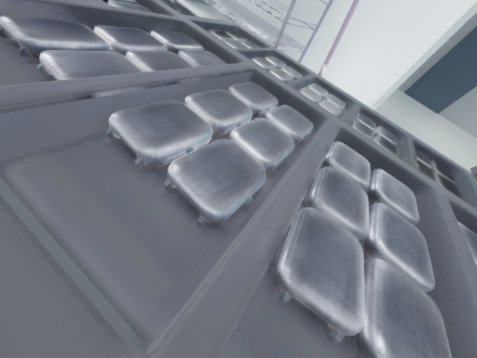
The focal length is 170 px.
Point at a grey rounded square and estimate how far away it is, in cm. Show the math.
Position in the image: (237, 177)
Opposite edges: (190, 152), (240, 206)
Size in pixels = √((240 − 190)² + (206 − 152)²) = 74 px
Physical size ≈ 3.6 cm
Depth = focal length × physical size ÷ size in pixels = 170 × 3.6 ÷ 74 = 8.3 cm
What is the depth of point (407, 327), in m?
0.066
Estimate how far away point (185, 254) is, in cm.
6.6
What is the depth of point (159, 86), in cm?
9.6
